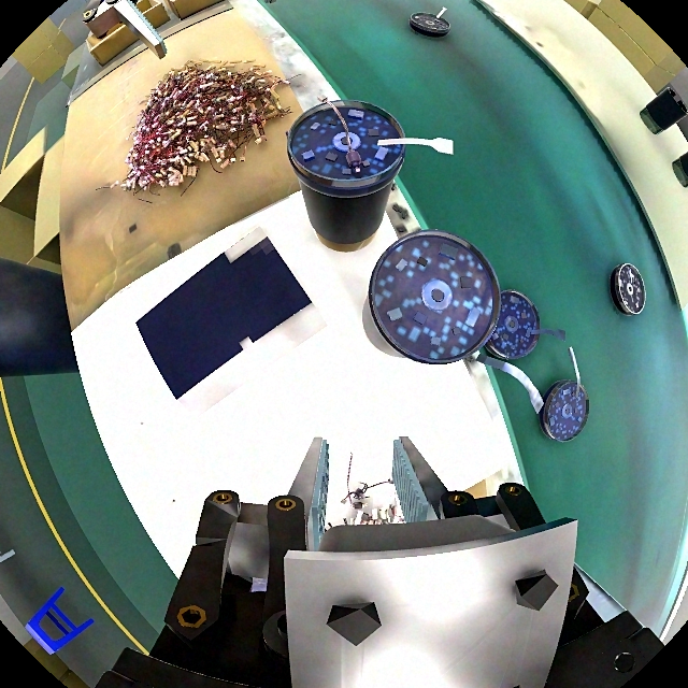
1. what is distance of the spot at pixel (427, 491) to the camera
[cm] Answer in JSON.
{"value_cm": 9.5}
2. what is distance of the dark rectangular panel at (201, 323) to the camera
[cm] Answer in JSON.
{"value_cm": 23.9}
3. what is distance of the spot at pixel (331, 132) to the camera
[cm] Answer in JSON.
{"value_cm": 14.3}
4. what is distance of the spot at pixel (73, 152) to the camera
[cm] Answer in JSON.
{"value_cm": 26.5}
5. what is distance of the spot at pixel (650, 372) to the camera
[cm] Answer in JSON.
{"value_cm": 26.9}
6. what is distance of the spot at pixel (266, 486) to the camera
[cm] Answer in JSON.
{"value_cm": 25.0}
